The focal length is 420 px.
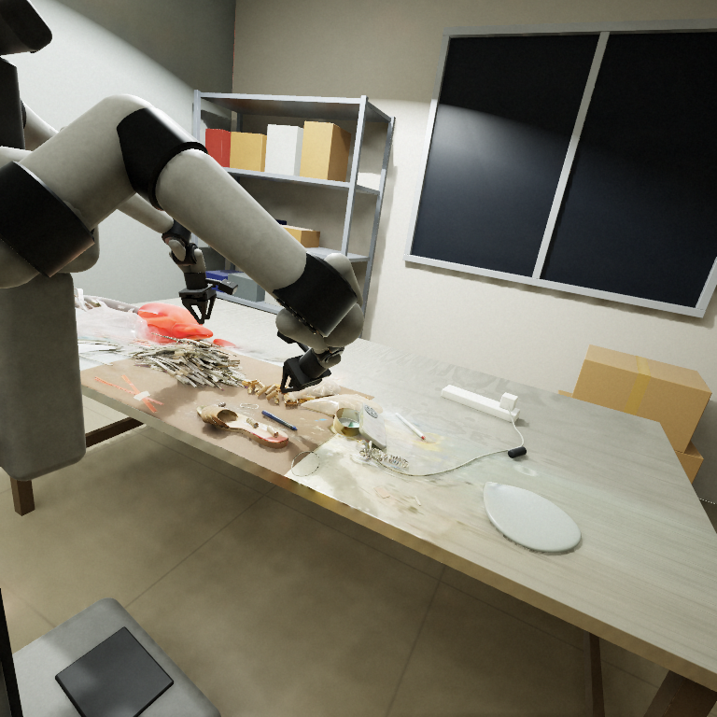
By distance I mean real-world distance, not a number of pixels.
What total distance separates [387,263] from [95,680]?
246.6cm

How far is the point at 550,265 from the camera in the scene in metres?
2.387

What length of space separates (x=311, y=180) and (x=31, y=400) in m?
2.234

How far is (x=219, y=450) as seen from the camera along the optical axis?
88.1cm

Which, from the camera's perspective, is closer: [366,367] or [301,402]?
[301,402]

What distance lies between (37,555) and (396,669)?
1207mm

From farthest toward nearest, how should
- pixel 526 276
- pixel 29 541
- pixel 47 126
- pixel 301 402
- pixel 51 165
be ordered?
pixel 526 276 > pixel 29 541 > pixel 301 402 > pixel 47 126 > pixel 51 165

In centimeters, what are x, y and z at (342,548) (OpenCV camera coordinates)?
(-6.3, 73.0, 160.4)

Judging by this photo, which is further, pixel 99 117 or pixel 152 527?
pixel 152 527

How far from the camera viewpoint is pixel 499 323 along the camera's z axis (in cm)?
259.3

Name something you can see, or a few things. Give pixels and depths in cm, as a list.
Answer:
- beige sandal (235, 423): 94.8 cm
- phone (368, 416): 102.7 cm
- round open container (345, 414): 106.5 cm

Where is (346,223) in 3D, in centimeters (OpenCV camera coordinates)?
(-6.7, -77.9, 241.1)

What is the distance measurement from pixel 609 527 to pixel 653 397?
1375 mm

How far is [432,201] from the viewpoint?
8.501 ft

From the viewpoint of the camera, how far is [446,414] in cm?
119.9

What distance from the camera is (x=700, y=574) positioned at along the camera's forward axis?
2.382ft

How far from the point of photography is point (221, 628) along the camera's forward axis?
4.067 ft

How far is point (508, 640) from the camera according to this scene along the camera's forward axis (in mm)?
1340
